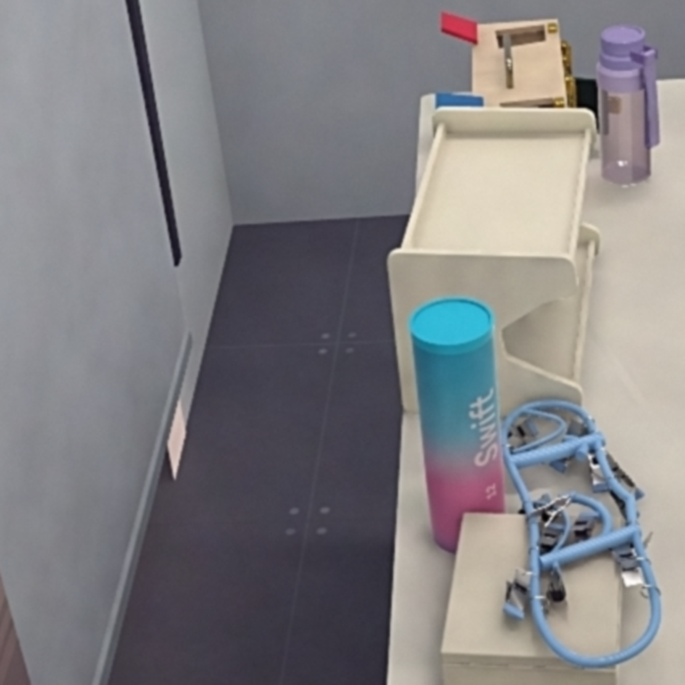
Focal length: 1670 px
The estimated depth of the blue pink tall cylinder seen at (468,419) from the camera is 1.4 metres.
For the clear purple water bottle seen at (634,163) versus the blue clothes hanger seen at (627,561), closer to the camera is the blue clothes hanger.
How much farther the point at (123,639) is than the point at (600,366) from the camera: 0.8 metres.
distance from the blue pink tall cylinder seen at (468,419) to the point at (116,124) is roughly 1.1 metres
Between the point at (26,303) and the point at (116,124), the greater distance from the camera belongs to the point at (116,124).
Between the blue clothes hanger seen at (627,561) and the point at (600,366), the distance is 0.4 metres.
